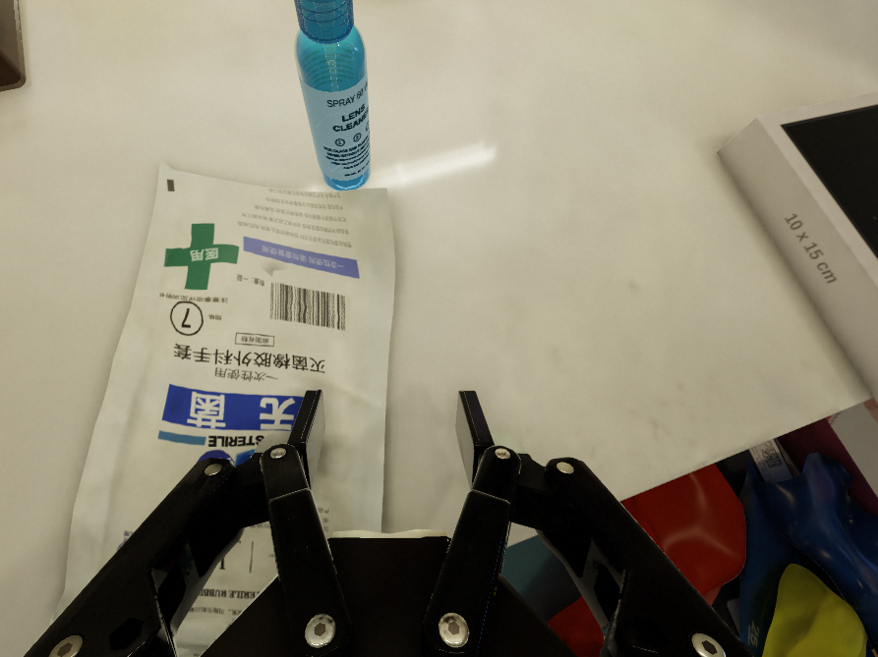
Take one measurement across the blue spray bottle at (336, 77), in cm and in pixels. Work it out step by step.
Real size ~ 3.0 cm
Opposite edges: (298, 80), (367, 75)
Size in pixels = sqrt((367 - 298)**2 + (80 - 75)**2) = 69 px
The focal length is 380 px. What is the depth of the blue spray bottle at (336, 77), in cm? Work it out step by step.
Distance = focal length * real size / size in pixels = 380 * 3.0 / 69 = 16.5 cm
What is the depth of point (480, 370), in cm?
20.0
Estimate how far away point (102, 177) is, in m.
0.231
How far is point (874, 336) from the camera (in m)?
0.194
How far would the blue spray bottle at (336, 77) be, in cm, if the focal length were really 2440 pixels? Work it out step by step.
Distance = focal length * real size / size in pixels = 2440 * 3.0 / 69 = 106.1 cm
